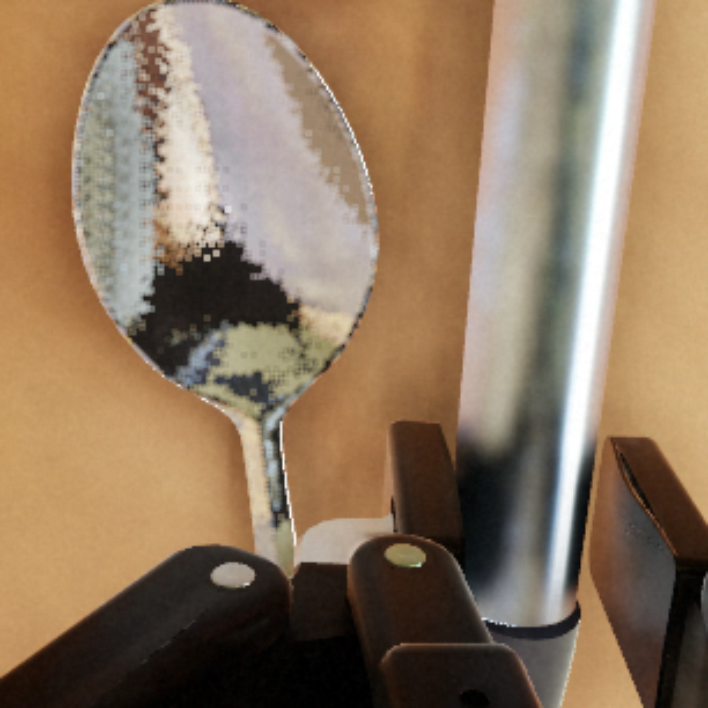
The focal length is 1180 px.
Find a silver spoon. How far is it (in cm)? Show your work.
Position in the image: (200, 128)
Edges: (131, 344), (373, 194)
Size in the image = √((373 − 131)² + (344 − 194)²) = 285 px
Physical size ≈ 4.2 cm
Distance = focal length × physical size / size in the image = 1180 × 4.2 / 285 = 17.4 cm
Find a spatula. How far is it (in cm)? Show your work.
Position in the image: (591, 96)
Edges: (479, 193), (629, 212)
Size in the image = √((629 − 479)² + (212 − 193)²) = 151 px
Physical size ≈ 1.8 cm
Distance = focal length × physical size / size in the image = 1180 × 1.8 / 151 = 14.1 cm
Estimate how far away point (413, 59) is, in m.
0.165
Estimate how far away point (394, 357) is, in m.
0.178
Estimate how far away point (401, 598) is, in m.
0.115
